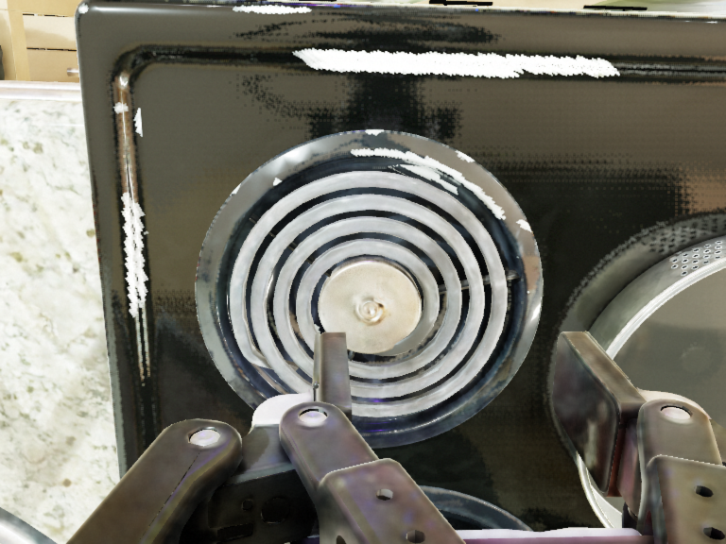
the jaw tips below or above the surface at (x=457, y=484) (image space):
above
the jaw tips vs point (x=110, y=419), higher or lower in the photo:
higher
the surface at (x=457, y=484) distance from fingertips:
264mm
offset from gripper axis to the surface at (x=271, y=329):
left 65mm; down 85mm
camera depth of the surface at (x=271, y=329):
402mm
